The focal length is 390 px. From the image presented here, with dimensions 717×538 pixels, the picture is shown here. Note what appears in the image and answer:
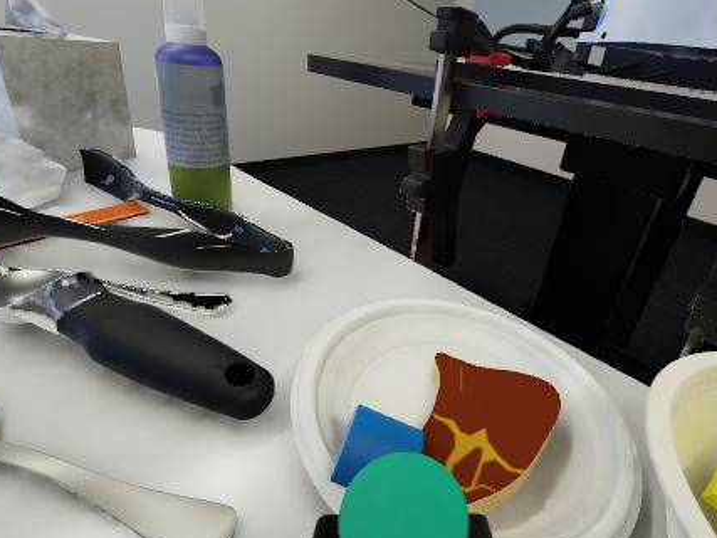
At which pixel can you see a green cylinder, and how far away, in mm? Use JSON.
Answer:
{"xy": [418, 506], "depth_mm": 92}

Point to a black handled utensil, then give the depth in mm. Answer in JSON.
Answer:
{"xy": [34, 296], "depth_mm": 226}

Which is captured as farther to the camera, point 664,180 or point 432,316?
point 664,180

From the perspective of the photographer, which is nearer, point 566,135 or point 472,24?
point 472,24

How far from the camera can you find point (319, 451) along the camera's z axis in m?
0.168

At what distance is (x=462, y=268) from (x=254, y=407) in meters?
1.680

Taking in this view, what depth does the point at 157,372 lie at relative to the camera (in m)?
0.201

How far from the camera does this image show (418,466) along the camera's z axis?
0.099 m

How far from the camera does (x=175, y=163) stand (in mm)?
354

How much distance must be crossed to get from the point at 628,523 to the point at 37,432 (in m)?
0.247

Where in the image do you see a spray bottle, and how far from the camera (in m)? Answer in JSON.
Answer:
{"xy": [193, 170], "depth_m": 0.354}

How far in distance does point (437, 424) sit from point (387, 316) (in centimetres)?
7.9

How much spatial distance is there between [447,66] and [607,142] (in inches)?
6.54

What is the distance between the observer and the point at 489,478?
0.161 m

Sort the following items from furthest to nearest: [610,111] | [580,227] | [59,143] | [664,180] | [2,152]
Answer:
[59,143], [2,152], [580,227], [664,180], [610,111]

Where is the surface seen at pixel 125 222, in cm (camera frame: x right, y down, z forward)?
(-19.2, -4.5, 36.8)

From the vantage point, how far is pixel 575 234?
361mm

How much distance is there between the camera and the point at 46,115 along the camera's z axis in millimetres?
420

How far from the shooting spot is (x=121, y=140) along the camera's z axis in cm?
49.3

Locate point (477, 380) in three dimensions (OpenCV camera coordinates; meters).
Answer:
(0.066, 0.056, 0.202)
